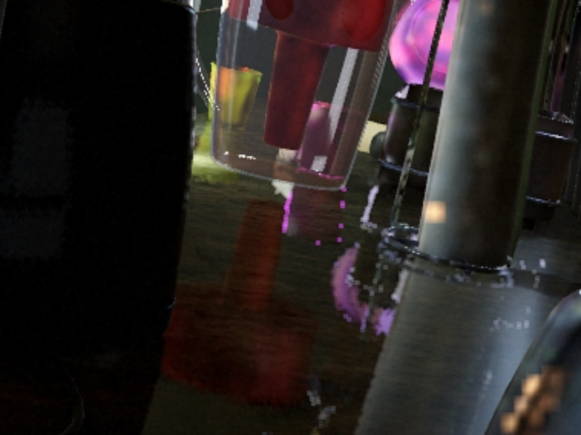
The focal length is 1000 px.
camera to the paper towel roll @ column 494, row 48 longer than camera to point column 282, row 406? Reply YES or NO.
YES.
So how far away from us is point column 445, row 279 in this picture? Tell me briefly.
Roughly 84.3 centimetres.
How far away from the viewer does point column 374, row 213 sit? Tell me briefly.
106.8 centimetres, roughly.
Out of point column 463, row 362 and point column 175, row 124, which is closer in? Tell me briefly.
Looks like point column 175, row 124.
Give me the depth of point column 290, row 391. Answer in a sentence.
It's roughly 52.1 centimetres from the lens.
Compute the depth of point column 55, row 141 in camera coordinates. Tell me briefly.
47.5 centimetres.
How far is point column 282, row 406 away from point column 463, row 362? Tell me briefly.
Estimated: 17.6 centimetres.
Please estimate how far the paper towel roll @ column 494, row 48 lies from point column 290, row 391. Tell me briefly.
roughly 44.9 centimetres
